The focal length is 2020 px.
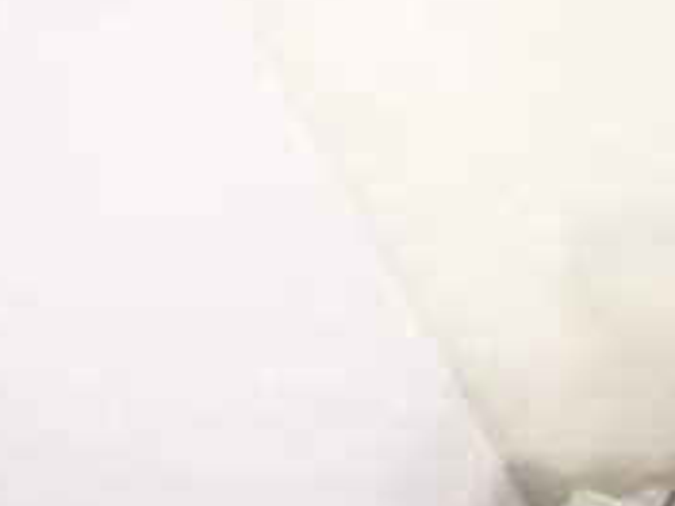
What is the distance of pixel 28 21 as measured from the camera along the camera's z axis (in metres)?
1.294

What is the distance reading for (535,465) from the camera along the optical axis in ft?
6.340

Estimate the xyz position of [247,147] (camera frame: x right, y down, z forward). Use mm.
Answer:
(-64, -76, 1457)

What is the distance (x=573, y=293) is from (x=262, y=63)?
47.7 cm

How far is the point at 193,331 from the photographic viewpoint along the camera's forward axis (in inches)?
61.73

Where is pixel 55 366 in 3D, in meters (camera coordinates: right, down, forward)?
(-0.208, 0.083, 1.526)

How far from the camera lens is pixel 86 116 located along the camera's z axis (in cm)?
137.0

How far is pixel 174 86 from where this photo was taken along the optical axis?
1.386 meters

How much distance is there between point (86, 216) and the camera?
143.4 centimetres

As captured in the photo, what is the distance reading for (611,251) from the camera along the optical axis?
175.3 cm

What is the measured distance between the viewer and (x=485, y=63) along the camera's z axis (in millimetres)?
1518

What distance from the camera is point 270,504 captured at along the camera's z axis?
69.56 inches

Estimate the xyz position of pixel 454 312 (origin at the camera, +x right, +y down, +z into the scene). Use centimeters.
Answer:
(9.9, 5.0, 171.2)
